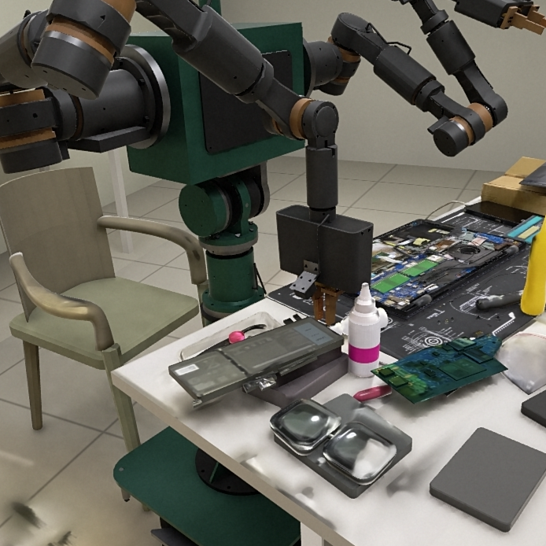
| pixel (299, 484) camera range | 635 mm |
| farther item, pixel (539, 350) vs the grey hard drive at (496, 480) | pixel (539, 350) |
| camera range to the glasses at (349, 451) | 638 mm |
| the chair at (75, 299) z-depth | 1568 mm |
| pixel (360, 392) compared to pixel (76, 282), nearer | pixel (360, 392) |
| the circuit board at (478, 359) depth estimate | 785 mm |
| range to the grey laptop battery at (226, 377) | 715 mm |
